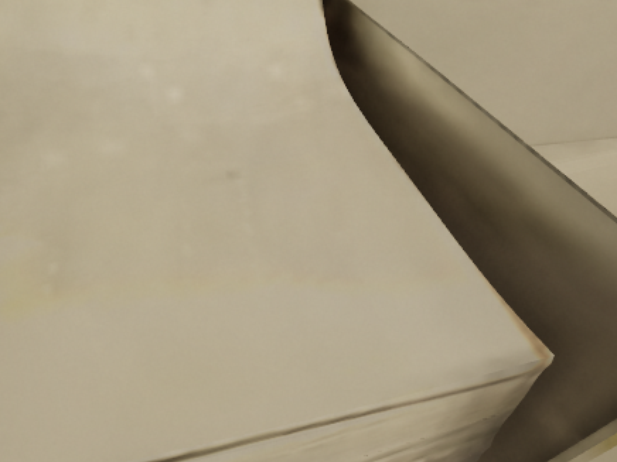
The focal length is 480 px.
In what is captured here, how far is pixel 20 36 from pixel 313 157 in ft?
0.269

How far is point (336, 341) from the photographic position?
0.089 meters

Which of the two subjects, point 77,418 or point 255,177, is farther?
point 255,177

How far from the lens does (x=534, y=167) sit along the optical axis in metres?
0.109

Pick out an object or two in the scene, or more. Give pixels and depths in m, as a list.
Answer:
- serviette (152,262): 0.091 m

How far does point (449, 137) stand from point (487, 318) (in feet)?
0.156

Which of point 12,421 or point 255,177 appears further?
point 255,177

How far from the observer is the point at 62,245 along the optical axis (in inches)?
3.48

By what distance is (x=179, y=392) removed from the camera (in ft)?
0.242

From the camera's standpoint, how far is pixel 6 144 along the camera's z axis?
0.323ft

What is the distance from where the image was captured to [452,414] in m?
0.097

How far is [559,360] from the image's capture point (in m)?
0.113

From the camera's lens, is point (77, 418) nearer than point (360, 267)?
Yes

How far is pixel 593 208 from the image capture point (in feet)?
0.330

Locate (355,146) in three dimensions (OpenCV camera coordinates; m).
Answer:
(0.011, -0.023, 0.127)

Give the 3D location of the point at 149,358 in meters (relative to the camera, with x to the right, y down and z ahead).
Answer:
(-0.026, 0.020, 0.076)

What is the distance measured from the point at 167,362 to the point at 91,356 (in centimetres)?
1.2

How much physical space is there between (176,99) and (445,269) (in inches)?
3.02
